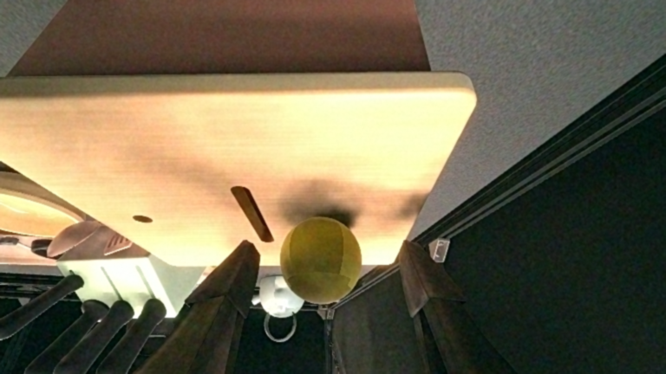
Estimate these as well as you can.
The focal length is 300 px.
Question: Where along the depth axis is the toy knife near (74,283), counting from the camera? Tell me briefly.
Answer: Approximately 22 cm.

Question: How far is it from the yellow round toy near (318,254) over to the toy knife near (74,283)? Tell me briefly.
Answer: They're about 22 cm apart.

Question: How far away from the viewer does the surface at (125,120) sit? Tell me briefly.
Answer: The depth is 8 cm.

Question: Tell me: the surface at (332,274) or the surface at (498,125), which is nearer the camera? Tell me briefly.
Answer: That's the surface at (332,274).

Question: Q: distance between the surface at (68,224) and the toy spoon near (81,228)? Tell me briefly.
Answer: My estimate is 20 cm.

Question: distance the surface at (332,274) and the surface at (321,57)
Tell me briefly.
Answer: The distance is about 8 cm.

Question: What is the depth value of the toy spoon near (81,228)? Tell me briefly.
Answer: About 23 cm.

